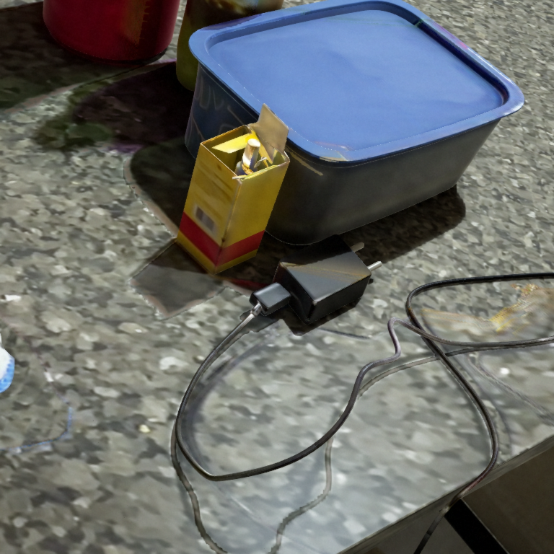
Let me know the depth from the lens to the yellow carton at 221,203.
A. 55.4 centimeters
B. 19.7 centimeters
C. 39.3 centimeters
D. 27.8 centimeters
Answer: A.
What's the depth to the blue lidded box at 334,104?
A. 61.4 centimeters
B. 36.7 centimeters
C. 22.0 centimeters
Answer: A.
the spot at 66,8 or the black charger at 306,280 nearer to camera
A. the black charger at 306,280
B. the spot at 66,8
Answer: A.
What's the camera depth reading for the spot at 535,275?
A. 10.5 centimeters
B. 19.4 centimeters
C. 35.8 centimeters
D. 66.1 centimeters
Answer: D.
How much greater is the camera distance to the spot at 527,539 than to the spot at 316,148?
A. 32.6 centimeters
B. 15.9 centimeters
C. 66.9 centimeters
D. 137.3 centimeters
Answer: A.
